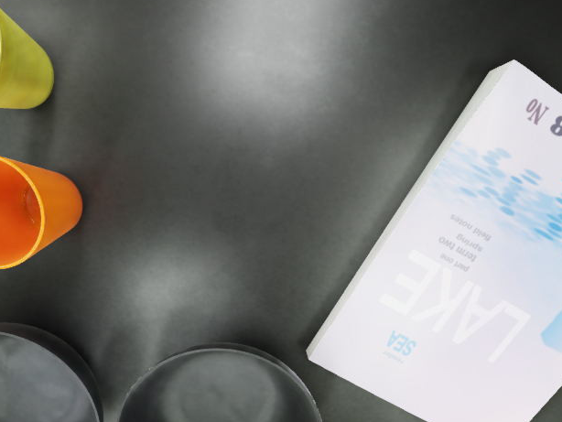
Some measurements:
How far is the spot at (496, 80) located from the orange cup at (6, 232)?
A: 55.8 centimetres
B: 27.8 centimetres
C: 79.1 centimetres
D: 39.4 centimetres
D

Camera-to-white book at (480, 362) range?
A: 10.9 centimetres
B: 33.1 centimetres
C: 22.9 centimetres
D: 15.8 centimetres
B

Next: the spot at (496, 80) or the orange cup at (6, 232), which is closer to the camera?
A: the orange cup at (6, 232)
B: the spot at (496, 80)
A

